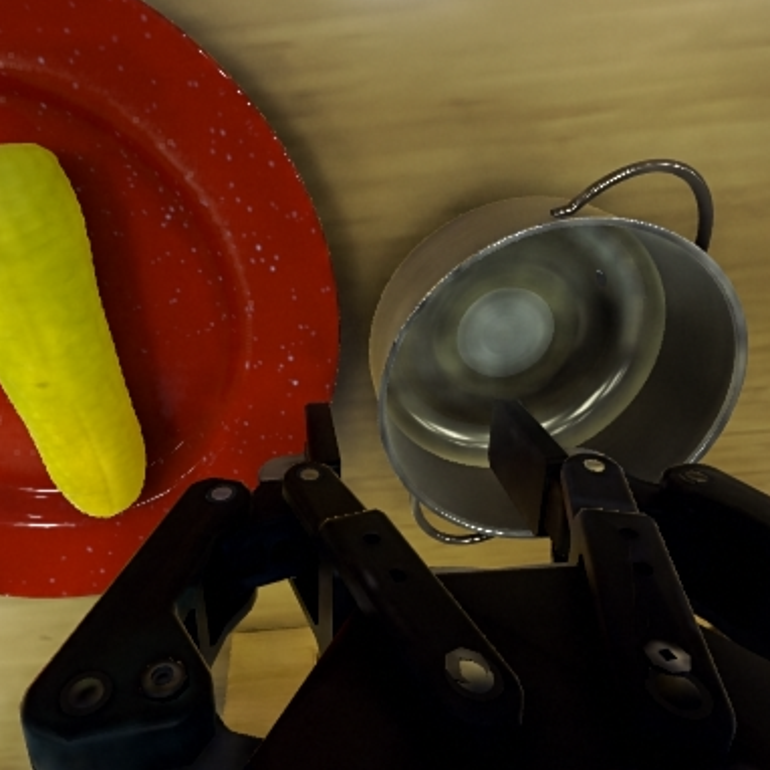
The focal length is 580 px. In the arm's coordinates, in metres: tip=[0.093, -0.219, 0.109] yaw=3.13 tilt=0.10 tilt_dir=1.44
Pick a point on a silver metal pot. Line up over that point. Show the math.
Silver metal pot: pixel (567, 327)
Going straight down, the gripper lands at: (377, 333)
Offset right in the image ≈ 0.079 m
Offset up in the image ≈ -0.001 m
Image right, in the arm's axes = (cos(yaw), sin(yaw)) = (cos(3.13), sin(3.13)) = (-1.000, 0.012)
Image up, in the arm's axes = (-sin(yaw), cos(yaw)) = (-0.012, -1.000)
Move = offset right × image right + offset up × image up = 0.079 × (-1.000, 0.012) + (-0.001) × (-0.012, -1.000) = (-0.079, 0.002) m
Target = tip + move = (0.093, -0.219) + (-0.079, 0.002) = (0.014, -0.217) m
Distance to move = √((-0.079)² + 0.002²) = 0.079 m
Lined up before the move (within 0.02 m)? 0.079 ≥ 0.02, so no
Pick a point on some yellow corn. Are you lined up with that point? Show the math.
Yellow corn: pixel (13, 218)
Going straight down, the gripper lands at: (377, 333)
Offset right in the image ≈ -0.118 m
Offset up in the image ≈ 0.057 m
Image right, in the arm's axes = (cos(yaw), sin(yaw)) = (cos(3.13), sin(3.13)) = (-1.000, 0.012)
Image up, in the arm's axes = (-sin(yaw), cos(yaw)) = (-0.012, -1.000)
Move = offset right × image right + offset up × image up = -0.118 × (-1.000, 0.012) + 0.057 × (-0.012, -1.000) = (0.117, -0.058) m
Target = tip + move = (0.093, -0.219) + (0.117, -0.058) = (0.210, -0.277) m
Distance to move = √(0.117² + (-0.058)²) = 0.131 m
Lined up (within 0.02 m)? 0.131 ≥ 0.02, so no
